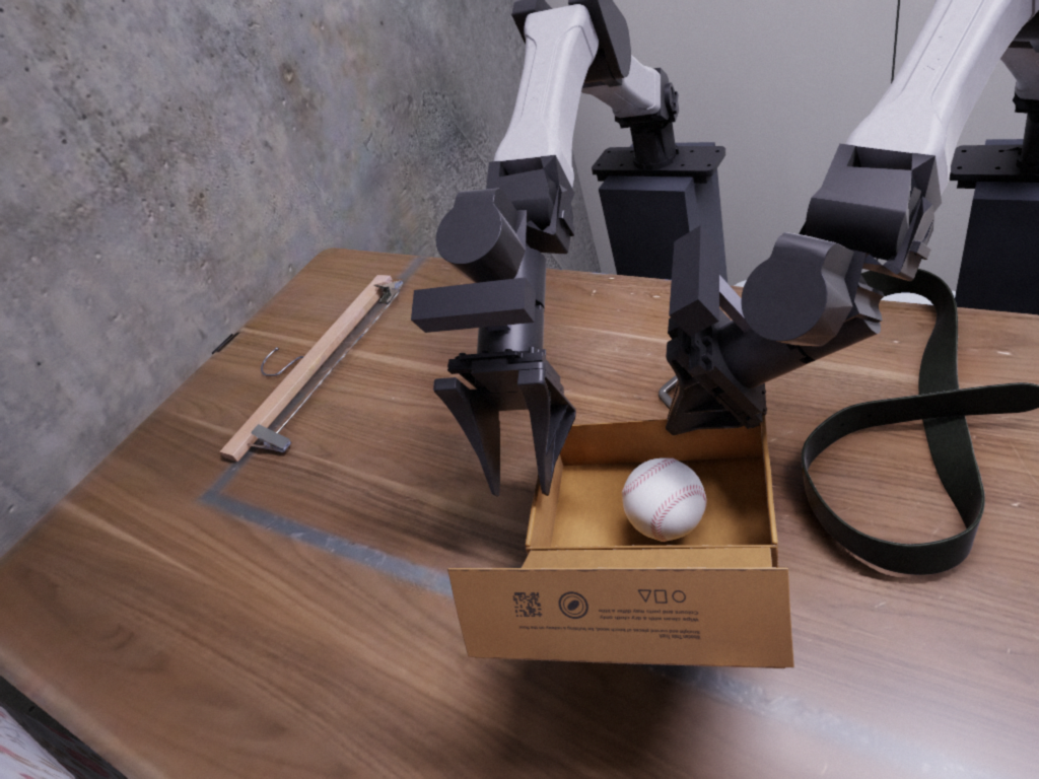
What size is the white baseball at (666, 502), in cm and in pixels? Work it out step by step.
Actual size ≈ 7.0 cm
Opposite edges: (634, 469), (693, 529)
Size in the image = √((693 - 634)² + (529 - 469)²) = 84 px
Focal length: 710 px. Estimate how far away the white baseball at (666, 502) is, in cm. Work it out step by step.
Depth = focal length · actual size / size in the image = 710 · 7.0 / 84 = 59.2 cm
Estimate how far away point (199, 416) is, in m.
0.965
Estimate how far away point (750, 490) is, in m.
0.644
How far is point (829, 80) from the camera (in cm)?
145.3
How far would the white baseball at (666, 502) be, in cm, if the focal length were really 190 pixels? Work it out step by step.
Depth = focal length · actual size / size in the image = 190 · 7.0 / 84 = 15.8 cm
